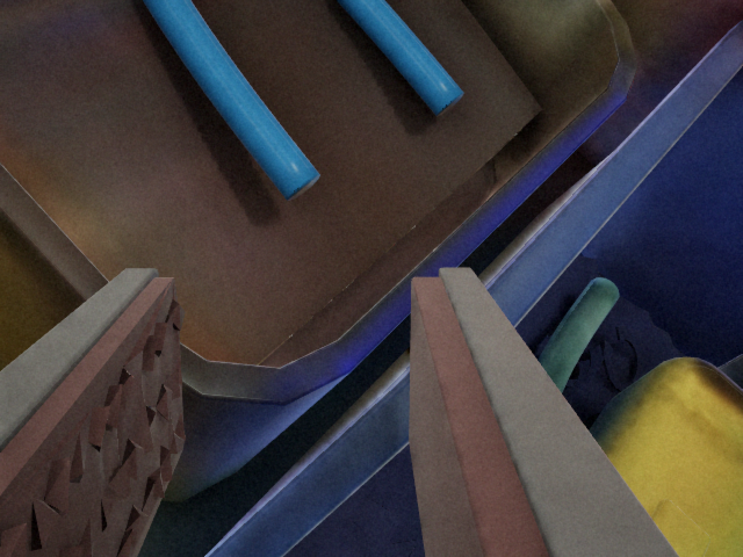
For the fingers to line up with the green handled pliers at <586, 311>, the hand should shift 6 cm right.
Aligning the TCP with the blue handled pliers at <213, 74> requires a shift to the left.
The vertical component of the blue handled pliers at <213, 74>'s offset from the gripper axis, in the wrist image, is 3 cm up.
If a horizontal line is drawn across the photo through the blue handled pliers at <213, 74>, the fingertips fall below it.
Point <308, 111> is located 12 cm from the end effector's fingertips.
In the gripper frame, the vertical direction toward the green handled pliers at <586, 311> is down.
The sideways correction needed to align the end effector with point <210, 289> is 2 cm left.
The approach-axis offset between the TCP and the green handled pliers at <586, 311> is 12 cm.
